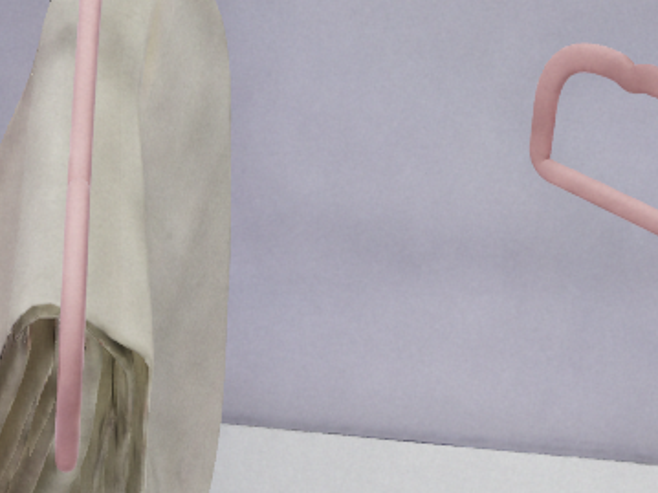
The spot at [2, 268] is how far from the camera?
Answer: 20.7 inches.
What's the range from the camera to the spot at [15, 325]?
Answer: 19.4 inches.
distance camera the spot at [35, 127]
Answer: 21.2 inches.
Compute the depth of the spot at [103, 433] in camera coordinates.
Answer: 20.6 inches.
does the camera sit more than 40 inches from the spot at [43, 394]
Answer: No.
